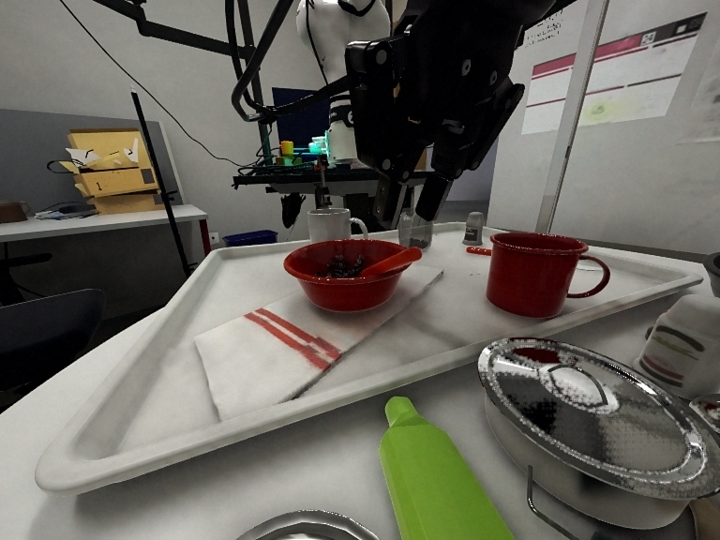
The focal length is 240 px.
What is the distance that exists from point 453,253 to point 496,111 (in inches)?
13.60

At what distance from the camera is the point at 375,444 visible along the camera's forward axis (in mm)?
151

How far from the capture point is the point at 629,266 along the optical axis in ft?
1.189

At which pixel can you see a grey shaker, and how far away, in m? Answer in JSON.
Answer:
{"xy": [472, 234], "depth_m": 0.535}

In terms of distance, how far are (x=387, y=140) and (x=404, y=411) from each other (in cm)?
16.3

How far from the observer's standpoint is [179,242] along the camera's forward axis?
1117 millimetres

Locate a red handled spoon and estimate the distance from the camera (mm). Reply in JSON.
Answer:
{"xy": [412, 257], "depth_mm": 195}

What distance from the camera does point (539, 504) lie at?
0.121 meters

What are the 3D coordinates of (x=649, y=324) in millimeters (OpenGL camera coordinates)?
(313, -59, -256)

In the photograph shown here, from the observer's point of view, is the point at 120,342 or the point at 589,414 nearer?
the point at 589,414

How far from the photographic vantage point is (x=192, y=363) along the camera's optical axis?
0.218m

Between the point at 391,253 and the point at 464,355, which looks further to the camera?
the point at 391,253

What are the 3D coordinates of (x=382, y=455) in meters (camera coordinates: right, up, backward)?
(0.012, -0.098, -0.126)

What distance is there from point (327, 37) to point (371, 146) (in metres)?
0.717

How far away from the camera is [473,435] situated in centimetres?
15.4

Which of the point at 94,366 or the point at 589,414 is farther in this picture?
the point at 94,366

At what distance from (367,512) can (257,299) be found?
271 mm

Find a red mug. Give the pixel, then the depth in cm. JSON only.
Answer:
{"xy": [517, 275], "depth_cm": 25.6}

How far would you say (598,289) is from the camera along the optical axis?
258 millimetres

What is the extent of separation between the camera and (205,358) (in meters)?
0.215

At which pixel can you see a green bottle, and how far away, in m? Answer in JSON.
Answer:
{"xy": [436, 467], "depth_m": 0.114}
